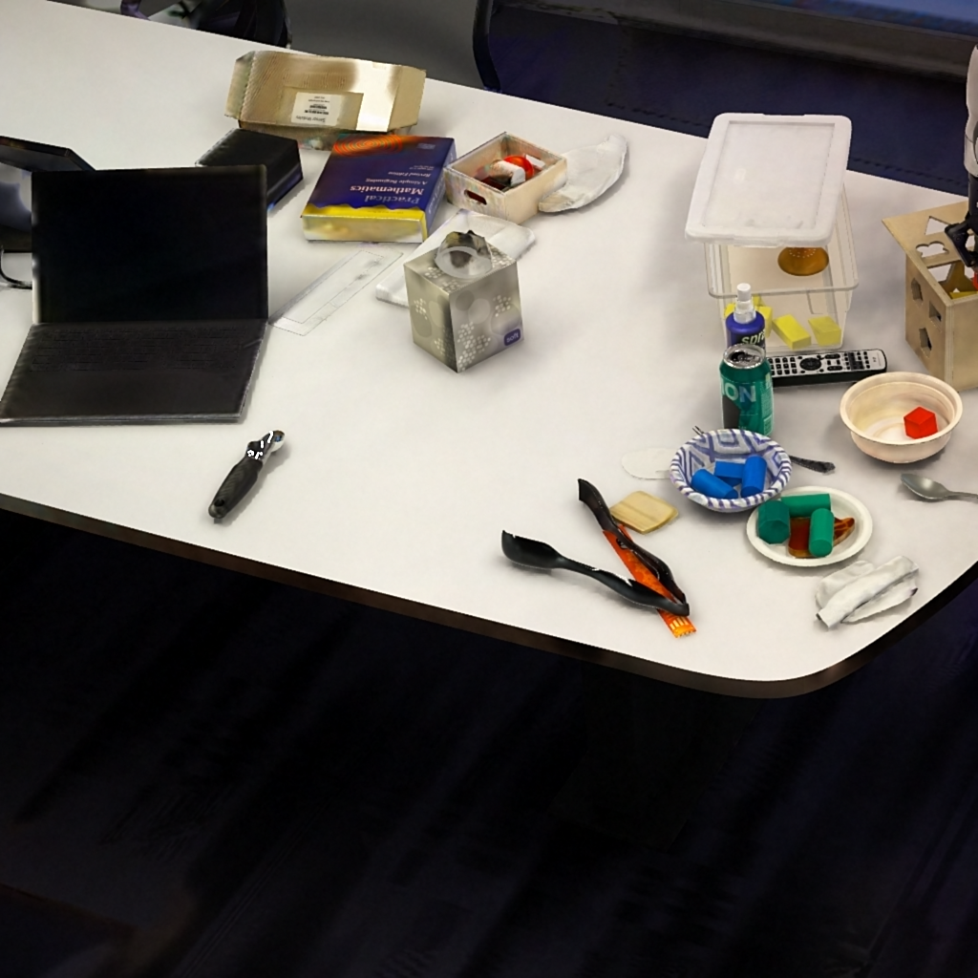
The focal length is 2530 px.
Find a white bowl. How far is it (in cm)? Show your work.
Pixel: (890, 396)
Edges: (841, 417), (961, 417)
Span in the image = 961 - 841 = 120 px
Real span ~ 14.9 cm
Depth = focal length * real span / span in the image = 2530 * 14.9 / 120 = 314.1 cm
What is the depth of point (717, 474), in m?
3.19
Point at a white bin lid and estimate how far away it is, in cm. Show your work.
Pixel: (800, 160)
Edges: (697, 177), (843, 183)
Span in the image = sqrt((843 - 697)**2 + (183 - 177)**2) = 146 px
Real span ~ 20.5 cm
Depth = focal length * real span / span in the image = 2530 * 20.5 / 146 = 355.2 cm
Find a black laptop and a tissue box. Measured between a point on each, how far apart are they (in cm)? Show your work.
Black laptop: at (190, 339), depth ~ 355.1 cm
Tissue box: at (461, 327), depth ~ 341.3 cm
Difference in the image plane ~ 38.3 cm
Depth difference = 355.1 - 341.3 = 13.8 cm
Total distance = sqrt(difference in the image plane**2 + depth difference**2) = sqrt(38.3**2 + 13.8**2) = 40.7 cm
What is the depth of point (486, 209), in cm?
373.9
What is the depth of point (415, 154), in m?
3.84
